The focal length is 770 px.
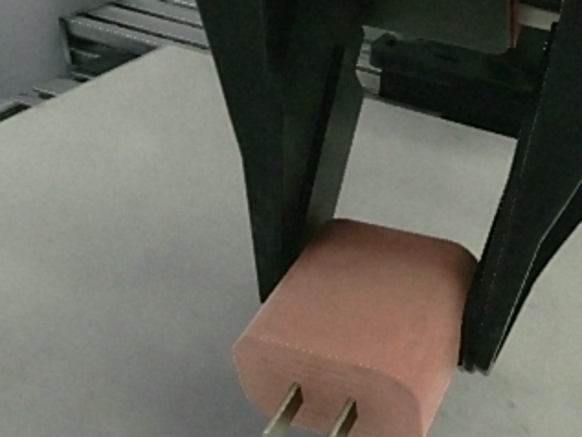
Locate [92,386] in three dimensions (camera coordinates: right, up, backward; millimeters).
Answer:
(-62, -54, -256)

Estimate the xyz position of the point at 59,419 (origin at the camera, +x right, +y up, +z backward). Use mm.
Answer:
(-69, -62, -244)

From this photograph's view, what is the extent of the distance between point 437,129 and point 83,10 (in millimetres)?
265

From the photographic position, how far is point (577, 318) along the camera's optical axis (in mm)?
290

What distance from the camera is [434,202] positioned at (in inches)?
14.34

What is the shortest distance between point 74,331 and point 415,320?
159mm

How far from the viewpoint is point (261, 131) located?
16.8cm

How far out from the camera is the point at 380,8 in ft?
0.665

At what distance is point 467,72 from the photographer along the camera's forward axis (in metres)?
0.440

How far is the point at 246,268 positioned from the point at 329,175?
0.128 metres

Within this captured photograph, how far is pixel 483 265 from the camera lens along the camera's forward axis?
16.3 centimetres

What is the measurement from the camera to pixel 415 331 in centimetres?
15.4

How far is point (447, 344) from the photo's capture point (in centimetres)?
15.8

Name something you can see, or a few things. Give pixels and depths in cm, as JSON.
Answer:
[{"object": "pink plug adapter", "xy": [360, 305], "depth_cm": 16.1}]
